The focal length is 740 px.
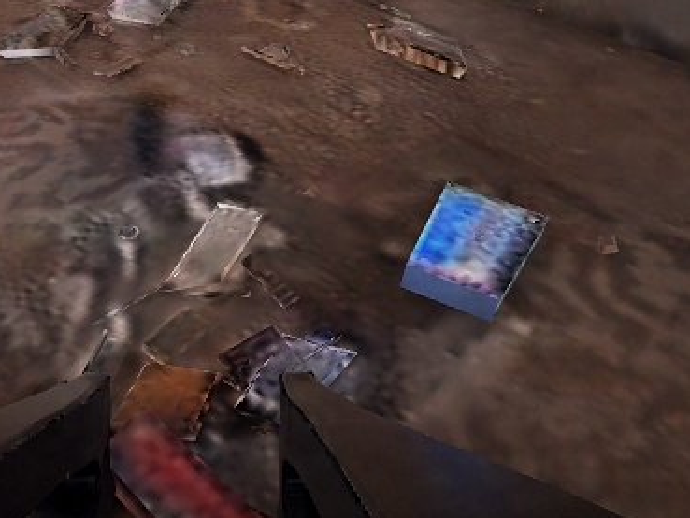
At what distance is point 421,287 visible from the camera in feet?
0.571

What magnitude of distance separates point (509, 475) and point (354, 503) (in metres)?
0.012

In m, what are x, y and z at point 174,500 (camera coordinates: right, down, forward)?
(-0.023, 0.032, 0.098)

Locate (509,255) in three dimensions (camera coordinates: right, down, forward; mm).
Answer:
(37, -1, 180)

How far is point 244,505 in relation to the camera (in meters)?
0.099

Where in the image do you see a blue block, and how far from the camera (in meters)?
(485,251), 0.179 meters

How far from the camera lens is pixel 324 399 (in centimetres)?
8.9

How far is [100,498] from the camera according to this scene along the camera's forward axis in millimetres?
93

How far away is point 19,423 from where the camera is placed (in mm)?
69

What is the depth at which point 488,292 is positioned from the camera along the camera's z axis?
0.169 meters

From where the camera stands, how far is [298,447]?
0.275ft

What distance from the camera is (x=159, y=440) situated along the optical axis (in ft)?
0.344
